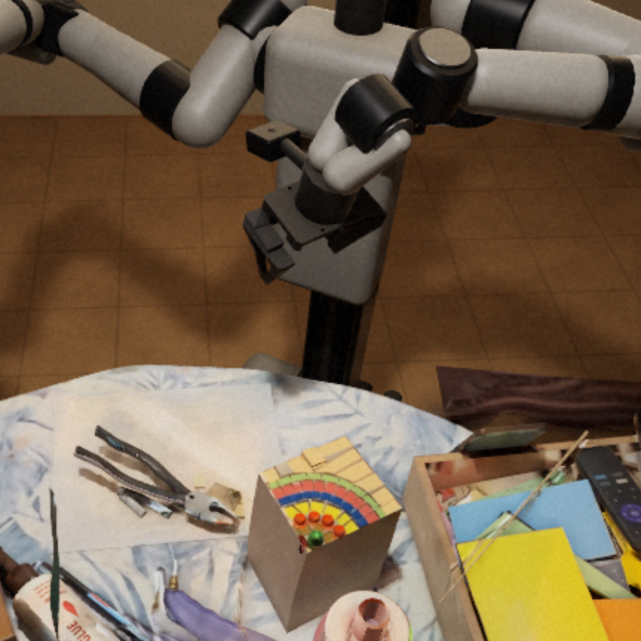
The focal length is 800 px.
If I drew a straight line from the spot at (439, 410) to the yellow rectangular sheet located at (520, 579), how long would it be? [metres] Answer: 1.28 meters
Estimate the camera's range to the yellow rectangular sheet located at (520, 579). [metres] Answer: 0.80 meters
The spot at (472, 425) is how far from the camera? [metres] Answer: 2.05 meters
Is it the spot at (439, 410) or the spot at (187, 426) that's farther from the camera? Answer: the spot at (439, 410)
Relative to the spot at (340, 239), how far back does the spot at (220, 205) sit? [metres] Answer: 1.79 meters
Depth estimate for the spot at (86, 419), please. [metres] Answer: 1.00 meters
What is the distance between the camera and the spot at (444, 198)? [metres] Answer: 2.73 meters
